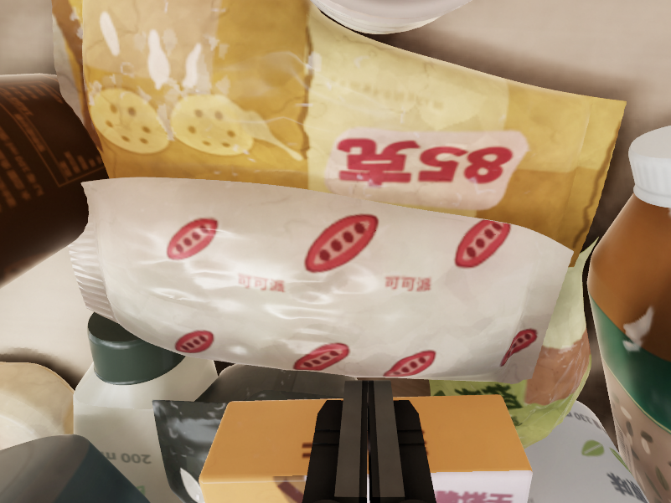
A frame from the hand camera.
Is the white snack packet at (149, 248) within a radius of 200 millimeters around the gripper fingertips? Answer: yes
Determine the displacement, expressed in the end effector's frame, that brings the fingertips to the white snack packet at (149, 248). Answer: left 63 millimeters; up 49 millimeters; forward 12 millimeters
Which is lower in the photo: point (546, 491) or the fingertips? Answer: point (546, 491)
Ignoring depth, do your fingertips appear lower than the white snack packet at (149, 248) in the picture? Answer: yes
